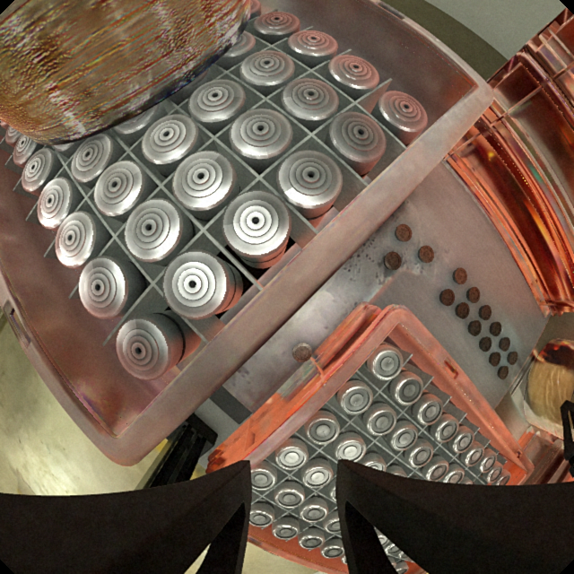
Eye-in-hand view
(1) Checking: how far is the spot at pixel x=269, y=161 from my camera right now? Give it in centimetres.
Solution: Around 14.4 cm.
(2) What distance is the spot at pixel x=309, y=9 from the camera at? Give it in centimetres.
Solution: Around 13.3 cm.
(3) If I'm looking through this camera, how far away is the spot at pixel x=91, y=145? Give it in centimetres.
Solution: Around 12.9 cm.
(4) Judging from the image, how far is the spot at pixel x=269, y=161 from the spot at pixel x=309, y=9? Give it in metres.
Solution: Around 0.148 m.
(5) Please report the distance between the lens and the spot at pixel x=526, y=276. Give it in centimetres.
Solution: Around 34.4 cm.
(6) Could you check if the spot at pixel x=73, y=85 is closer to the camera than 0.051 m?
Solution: No.
